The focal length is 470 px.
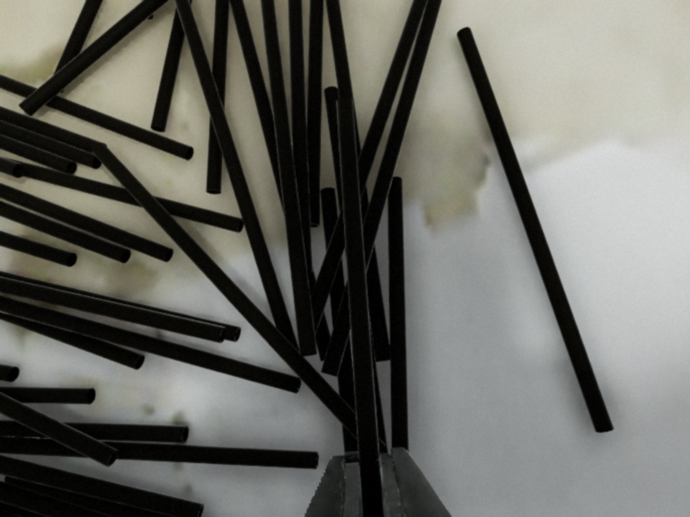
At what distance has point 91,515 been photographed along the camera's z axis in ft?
0.385

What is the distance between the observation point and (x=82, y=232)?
5.30 inches

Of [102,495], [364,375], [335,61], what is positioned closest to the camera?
[364,375]

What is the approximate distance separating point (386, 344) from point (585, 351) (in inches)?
1.94

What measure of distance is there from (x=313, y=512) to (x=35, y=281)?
10.9 cm

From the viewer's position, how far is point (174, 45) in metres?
0.144

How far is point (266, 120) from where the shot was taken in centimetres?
13.6

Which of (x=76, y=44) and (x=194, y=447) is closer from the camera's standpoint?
(x=194, y=447)

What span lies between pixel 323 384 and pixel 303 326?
0.015m

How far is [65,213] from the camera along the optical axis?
0.135m

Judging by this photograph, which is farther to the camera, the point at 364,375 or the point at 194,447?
the point at 194,447

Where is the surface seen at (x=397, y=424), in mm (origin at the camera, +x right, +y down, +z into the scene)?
(13, 41, 114)

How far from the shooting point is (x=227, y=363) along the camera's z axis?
0.122 meters

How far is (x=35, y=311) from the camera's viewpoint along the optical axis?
127 millimetres

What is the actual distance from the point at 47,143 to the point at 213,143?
2.03 inches

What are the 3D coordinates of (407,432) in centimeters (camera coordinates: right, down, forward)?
(1.5, 4.2, 11.4)

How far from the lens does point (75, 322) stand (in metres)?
0.126
